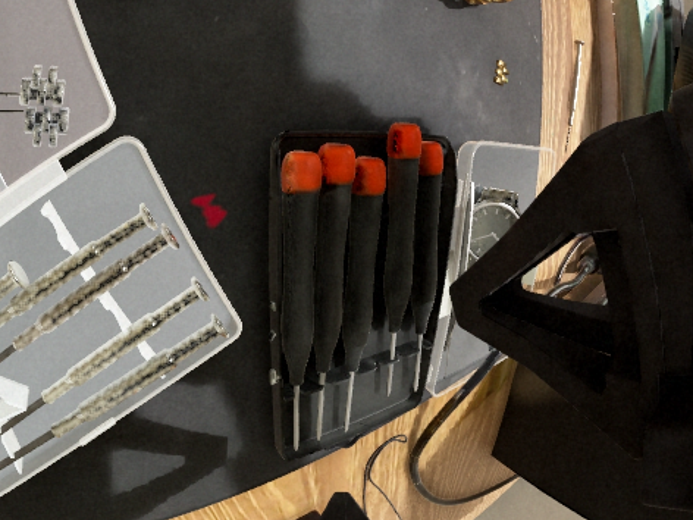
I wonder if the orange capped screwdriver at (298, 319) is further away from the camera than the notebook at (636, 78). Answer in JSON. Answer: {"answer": false}
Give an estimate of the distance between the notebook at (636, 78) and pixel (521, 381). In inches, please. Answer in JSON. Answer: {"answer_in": 9.2}
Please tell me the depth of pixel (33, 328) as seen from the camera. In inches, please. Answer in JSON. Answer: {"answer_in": 2.9}
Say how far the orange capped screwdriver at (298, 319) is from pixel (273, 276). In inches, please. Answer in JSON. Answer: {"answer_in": 0.6}
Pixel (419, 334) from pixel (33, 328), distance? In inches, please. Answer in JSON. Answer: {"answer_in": 5.4}
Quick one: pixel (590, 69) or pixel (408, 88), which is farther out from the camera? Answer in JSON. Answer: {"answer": "pixel (590, 69)"}
